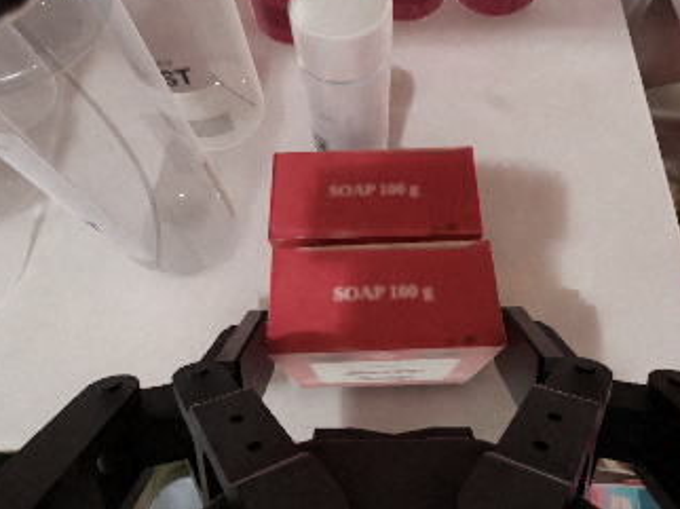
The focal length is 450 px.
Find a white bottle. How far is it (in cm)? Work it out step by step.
Location: (343, 77)
Endpoints: (298, 59), (390, 59)
Apparent span = 390 - 298 = 92 px
True span ~ 3.0 cm
Depth = focal length * true span / apparent span = 450 * 3.0 / 92 = 14.7 cm
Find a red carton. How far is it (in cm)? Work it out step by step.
Location: (313, 336)
Endpoints: (268, 318), (500, 310)
Apparent span = sqrt((500 - 268)**2 + (318 - 310)**2) = 232 px
True span ~ 7.1 cm
Depth = focal length * true span / apparent span = 450 * 7.1 / 232 = 13.8 cm
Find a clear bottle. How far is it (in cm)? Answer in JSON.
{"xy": [60, 81], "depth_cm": 10.8}
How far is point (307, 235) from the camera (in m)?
0.149
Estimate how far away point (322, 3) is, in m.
0.138
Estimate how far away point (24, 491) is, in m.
0.073
